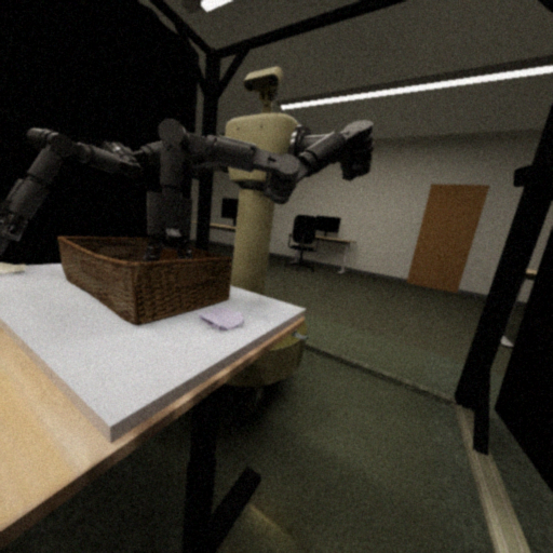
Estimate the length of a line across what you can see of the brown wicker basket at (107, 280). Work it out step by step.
Real span: about 43.3 cm
Edges: (66, 279), (229, 283)
Apparent span = sqrt((229 - 66)^2 + (283 - 279)^2) = 163 px
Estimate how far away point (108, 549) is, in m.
0.574
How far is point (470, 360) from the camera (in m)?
1.190
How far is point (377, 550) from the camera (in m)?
0.637
